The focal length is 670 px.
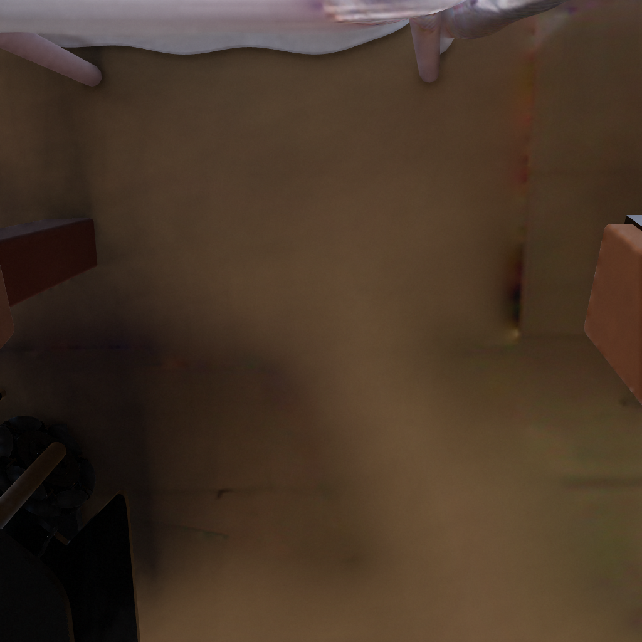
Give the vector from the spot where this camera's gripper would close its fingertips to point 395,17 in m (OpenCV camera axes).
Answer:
(0.045, -0.166, 0.295)

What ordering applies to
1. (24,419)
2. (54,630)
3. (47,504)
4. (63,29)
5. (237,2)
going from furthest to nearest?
(24,419) → (47,504) → (54,630) → (63,29) → (237,2)

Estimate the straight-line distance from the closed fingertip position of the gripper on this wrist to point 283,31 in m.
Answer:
0.421

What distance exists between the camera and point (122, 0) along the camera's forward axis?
36.3 cm

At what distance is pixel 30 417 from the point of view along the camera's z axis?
0.821 metres

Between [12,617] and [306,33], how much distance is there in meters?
0.532

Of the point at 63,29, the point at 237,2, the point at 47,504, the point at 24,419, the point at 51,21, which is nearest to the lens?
the point at 237,2

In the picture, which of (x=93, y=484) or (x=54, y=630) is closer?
(x=54, y=630)

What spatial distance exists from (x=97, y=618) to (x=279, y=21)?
27.57 inches

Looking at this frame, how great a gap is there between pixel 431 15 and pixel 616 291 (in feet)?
1.392

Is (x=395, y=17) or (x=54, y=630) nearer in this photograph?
(x=395, y=17)

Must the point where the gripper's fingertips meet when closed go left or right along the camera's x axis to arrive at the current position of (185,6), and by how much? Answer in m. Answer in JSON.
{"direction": "left", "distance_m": 0.072}

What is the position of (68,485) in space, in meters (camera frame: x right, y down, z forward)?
(-0.296, 0.193, 0.787)

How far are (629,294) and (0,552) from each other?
0.602m

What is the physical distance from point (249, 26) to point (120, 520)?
0.562 m

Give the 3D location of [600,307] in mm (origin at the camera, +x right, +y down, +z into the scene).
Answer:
(35, -2, 83)

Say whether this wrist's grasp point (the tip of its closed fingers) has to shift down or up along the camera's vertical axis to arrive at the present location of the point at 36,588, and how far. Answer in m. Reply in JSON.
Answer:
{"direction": "down", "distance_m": 0.231}

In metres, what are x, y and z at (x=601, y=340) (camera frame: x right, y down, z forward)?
(0.035, 0.002, 0.083)

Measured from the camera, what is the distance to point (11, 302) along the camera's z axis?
58.8 cm

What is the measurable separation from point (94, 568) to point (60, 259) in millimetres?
357

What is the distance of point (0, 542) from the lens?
55.7 cm

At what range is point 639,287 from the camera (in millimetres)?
73

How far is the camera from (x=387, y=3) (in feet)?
1.201

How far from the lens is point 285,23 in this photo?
0.400m

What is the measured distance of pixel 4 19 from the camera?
38.4 centimetres

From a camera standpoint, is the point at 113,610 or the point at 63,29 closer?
the point at 63,29

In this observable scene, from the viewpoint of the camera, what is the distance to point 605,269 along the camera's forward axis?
0.268 feet
